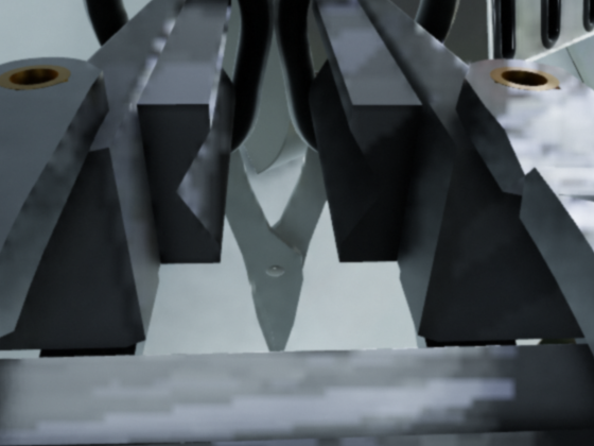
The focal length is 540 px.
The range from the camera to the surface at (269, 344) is 21.9 centimetres.
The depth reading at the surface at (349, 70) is 6.6 centimetres.
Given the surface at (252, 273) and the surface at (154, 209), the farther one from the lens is the surface at (252, 273).
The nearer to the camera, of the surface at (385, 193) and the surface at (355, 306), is the surface at (385, 193).
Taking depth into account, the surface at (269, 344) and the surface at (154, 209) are 16.3 centimetres apart.
